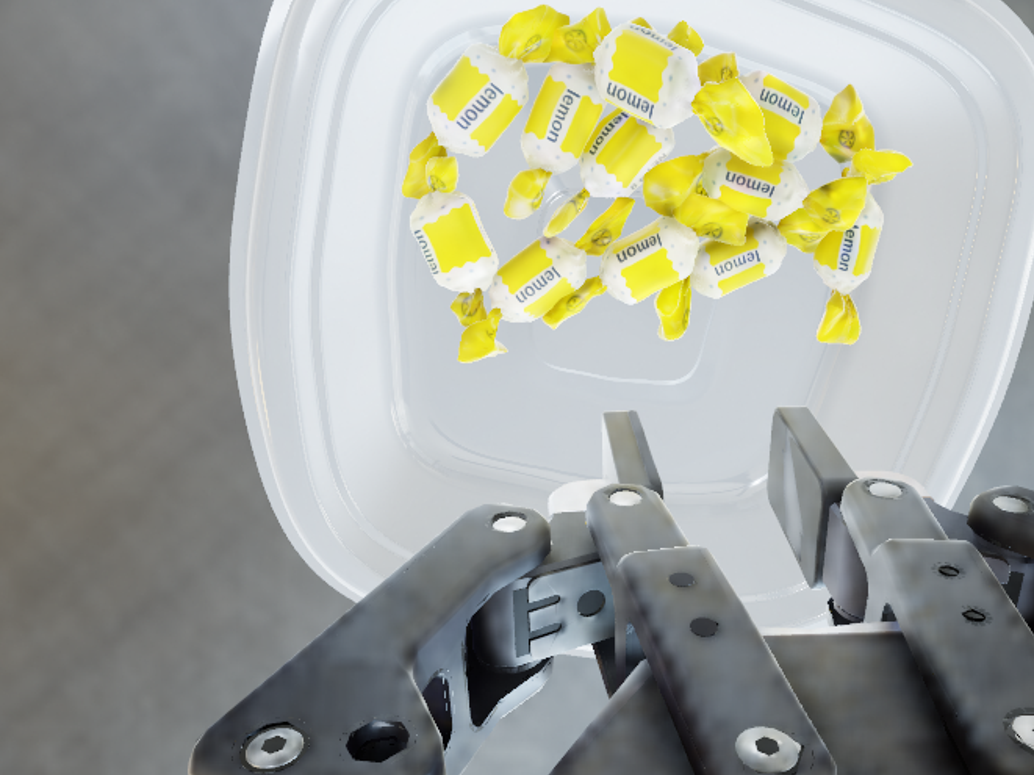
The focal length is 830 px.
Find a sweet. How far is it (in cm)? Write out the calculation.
Location: (721, 276)
Opposite edges: (656, 311), (808, 214)
Size in pixels = sqrt((808 - 656)^2 + (311 - 214)^2) = 180 px
Physical size ≈ 4.6 cm
Depth = focal length * physical size / size in pixels = 830 * 4.6 / 180 = 21.2 cm
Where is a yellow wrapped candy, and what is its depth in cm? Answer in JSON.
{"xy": [848, 255], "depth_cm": 21.8}
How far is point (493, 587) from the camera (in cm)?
11.1
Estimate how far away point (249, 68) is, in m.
0.205
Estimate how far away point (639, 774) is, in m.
0.079
